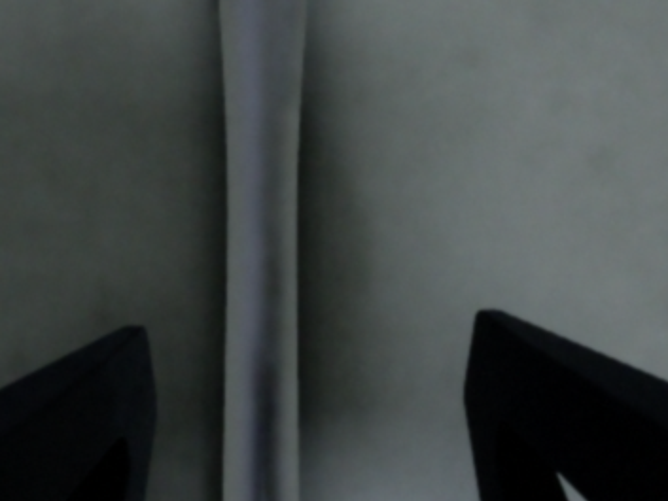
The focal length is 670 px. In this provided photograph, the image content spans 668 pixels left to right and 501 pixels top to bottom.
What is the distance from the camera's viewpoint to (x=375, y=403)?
0.389 feet

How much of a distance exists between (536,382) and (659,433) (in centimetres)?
1.9

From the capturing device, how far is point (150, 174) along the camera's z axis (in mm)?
120

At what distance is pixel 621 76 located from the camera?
0.127 meters

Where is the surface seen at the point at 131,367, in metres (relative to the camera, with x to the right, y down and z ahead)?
(-0.023, 0.014, 0.075)

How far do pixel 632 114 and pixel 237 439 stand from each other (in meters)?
0.092

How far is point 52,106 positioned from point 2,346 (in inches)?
1.74

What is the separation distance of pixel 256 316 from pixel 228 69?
0.042 m

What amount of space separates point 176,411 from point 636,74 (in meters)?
0.104

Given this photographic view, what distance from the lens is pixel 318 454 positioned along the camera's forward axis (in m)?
0.117

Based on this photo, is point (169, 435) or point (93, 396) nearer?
point (93, 396)

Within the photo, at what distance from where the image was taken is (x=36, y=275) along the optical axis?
0.117 metres

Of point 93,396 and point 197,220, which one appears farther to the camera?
point 197,220

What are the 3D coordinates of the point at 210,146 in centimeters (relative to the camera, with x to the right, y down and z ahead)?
(-2.3, -1.9, 12.1)

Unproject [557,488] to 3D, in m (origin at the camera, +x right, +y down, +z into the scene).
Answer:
(0.024, 0.026, 0.071)

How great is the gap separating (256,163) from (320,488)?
0.058 meters

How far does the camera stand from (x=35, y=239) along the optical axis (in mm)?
118

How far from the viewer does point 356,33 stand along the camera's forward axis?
125mm

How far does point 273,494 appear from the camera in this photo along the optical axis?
10.1cm

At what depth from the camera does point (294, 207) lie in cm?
11.1

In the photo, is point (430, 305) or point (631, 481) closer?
point (631, 481)
